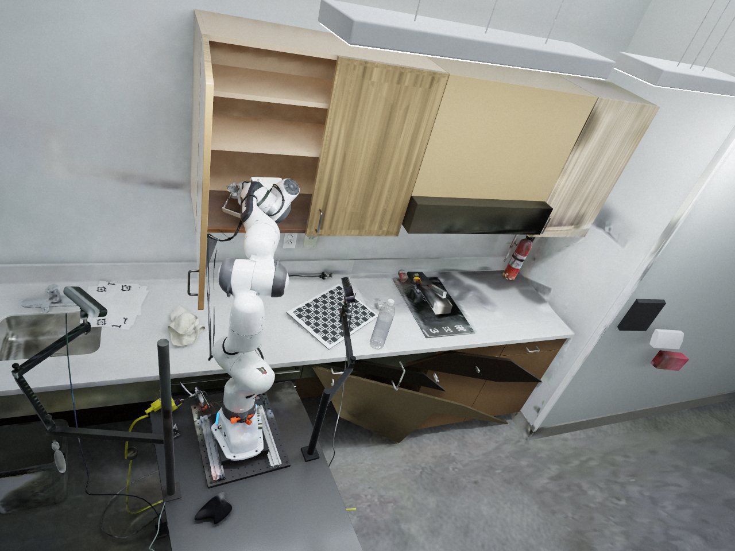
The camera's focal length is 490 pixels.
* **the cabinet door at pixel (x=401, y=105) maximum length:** 0.75 meters
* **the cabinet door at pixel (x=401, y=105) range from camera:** 1.93 meters
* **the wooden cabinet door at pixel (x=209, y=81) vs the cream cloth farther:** the cream cloth
